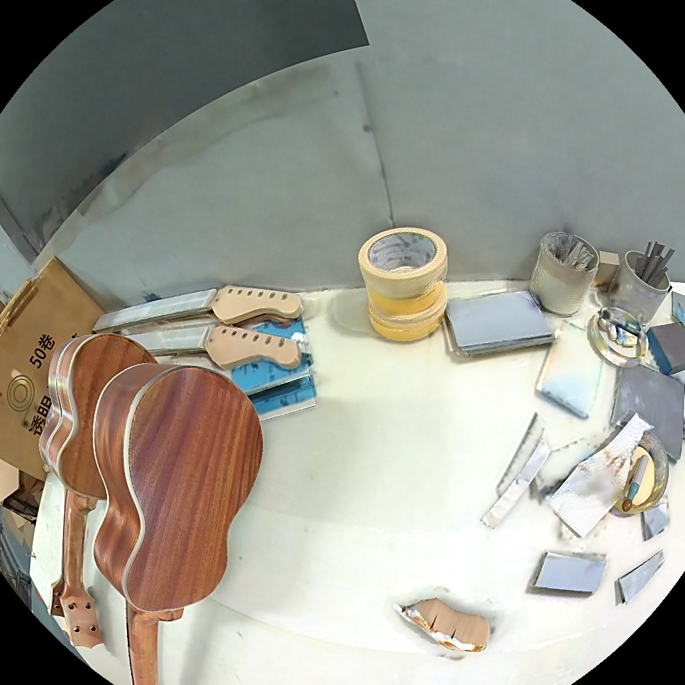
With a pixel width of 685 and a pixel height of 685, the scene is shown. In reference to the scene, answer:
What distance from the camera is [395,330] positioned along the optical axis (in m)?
0.34

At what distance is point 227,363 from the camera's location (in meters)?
0.39

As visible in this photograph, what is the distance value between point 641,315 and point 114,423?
0.59 m

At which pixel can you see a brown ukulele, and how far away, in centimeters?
[169,441], 18.0 centimeters

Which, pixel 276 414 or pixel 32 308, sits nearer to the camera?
pixel 276 414

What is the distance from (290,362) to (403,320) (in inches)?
5.86

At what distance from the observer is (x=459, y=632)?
0.12m

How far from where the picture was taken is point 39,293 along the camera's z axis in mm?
413

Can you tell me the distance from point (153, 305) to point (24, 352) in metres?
0.40

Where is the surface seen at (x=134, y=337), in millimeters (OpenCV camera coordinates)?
(-454, -11, 503)

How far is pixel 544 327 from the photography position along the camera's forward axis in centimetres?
28.7

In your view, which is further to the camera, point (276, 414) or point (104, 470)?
point (276, 414)

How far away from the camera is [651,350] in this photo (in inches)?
8.62

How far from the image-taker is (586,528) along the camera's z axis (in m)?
0.15

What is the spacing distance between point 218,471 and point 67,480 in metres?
0.24

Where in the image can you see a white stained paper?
(597, 482)

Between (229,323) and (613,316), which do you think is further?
(229,323)

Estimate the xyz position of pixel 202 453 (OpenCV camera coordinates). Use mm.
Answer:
(-121, 96, 212)

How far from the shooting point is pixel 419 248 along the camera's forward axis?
333 mm
